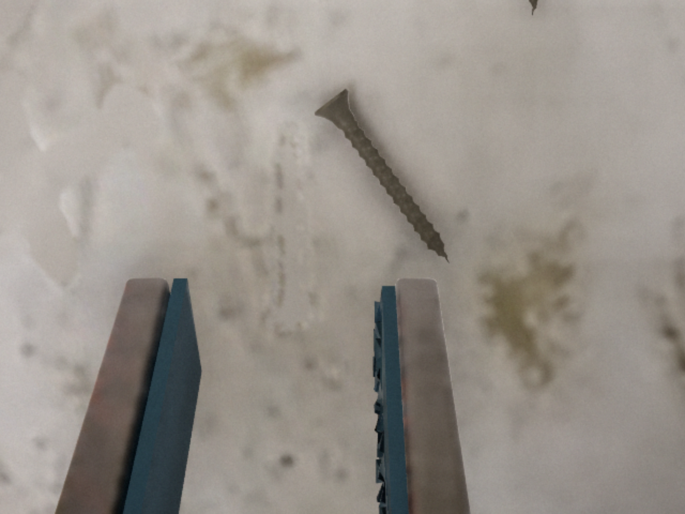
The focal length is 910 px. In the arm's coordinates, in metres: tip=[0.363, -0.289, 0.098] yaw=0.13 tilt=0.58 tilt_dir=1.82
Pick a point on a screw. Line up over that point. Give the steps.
Screw: at (338, 109)
Where the gripper would land: (314, 282)
Error right in the picture ≈ 0.005 m
Error up in the picture ≈ 0.034 m
Picture right, in the arm's axes = (cos(yaw), sin(yaw)) = (cos(0.13), sin(0.13)) = (0.992, 0.130)
Picture up, in the arm's axes = (-sin(yaw), cos(yaw)) = (-0.130, 0.992)
Move = error right * picture right + error up * picture up = 0.005 * (0.992, 0.130) + 0.034 * (-0.130, 0.992) = (0.001, 0.034) m
New position = tip + move = (0.363, -0.289) + (0.001, 0.034) = (0.364, -0.255) m
Distance to move = sqrt(0.001^2 + 0.034^2) = 0.034 m
Lined up before moving (within 0.02 m)? 0.034 >= 0.02, so no
